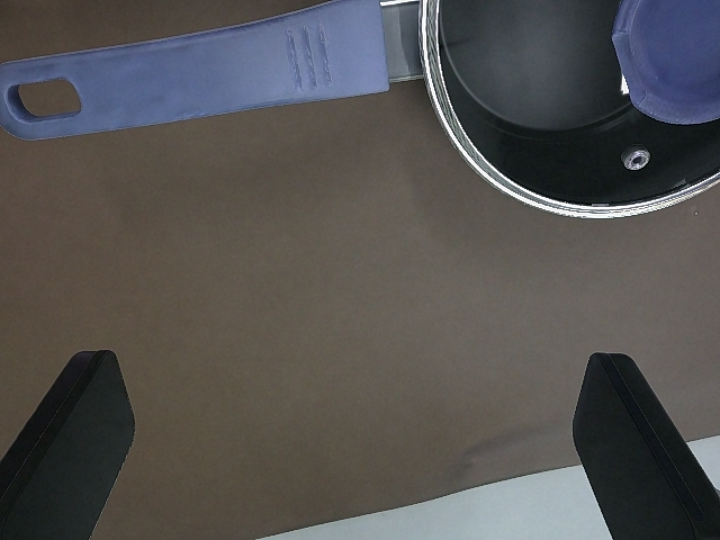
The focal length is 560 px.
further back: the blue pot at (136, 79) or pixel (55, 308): Pixel (55, 308)
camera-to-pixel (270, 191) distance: 0.340 meters
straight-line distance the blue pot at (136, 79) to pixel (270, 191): 0.132 meters
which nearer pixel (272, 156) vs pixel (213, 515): Pixel (272, 156)
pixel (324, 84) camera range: 0.230 meters
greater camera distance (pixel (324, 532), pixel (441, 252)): Pixel (324, 532)
